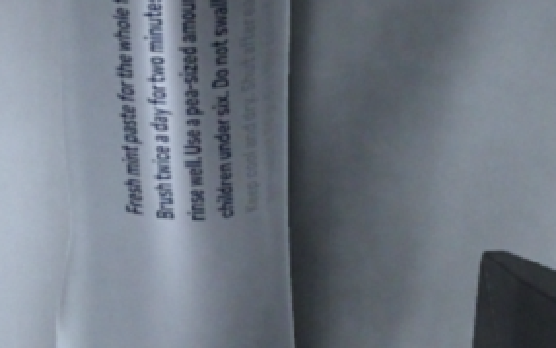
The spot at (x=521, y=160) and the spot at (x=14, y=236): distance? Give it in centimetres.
approximately 8.5 cm
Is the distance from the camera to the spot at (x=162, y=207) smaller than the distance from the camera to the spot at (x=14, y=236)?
yes
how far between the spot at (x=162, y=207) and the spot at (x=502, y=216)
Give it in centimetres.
approximately 6.4 cm
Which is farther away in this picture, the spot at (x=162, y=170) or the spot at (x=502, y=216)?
the spot at (x=502, y=216)
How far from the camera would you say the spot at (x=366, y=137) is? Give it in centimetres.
approximately 21.7 cm
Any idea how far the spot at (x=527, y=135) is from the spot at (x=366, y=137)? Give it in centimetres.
approximately 2.6 cm
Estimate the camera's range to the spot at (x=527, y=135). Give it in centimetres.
approximately 21.8 cm
